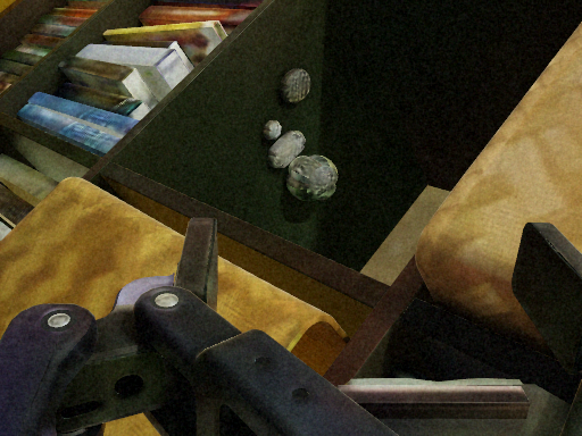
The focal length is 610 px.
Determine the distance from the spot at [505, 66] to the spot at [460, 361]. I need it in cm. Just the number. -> 42.3
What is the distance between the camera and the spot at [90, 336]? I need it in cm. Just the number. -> 10.5
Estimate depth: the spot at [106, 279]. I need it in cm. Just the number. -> 40.8
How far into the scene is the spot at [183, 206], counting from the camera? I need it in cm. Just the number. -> 46.2
